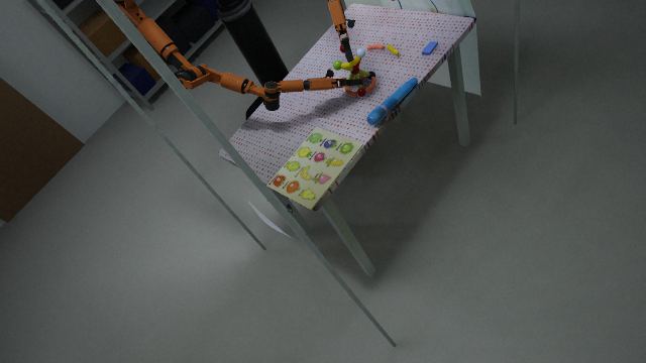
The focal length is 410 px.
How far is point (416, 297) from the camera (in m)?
1.794
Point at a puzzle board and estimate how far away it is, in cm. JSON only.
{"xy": [297, 198], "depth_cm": 137.3}
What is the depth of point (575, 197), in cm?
180.0
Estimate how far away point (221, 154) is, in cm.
165.3
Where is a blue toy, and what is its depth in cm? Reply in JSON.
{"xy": [395, 98], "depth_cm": 143.7}
